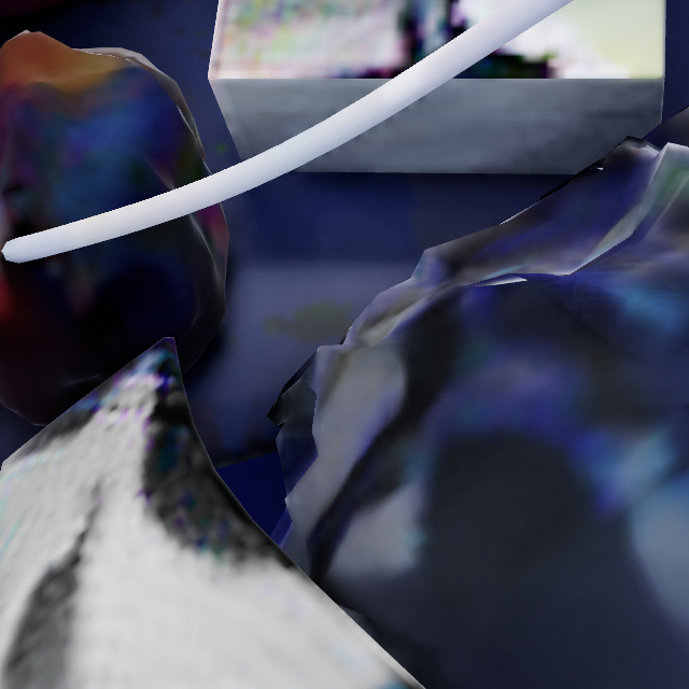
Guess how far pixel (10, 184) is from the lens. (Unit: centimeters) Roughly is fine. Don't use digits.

thirty-seven centimetres

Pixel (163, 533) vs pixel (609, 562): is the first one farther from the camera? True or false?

true

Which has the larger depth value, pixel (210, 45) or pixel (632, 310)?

pixel (210, 45)

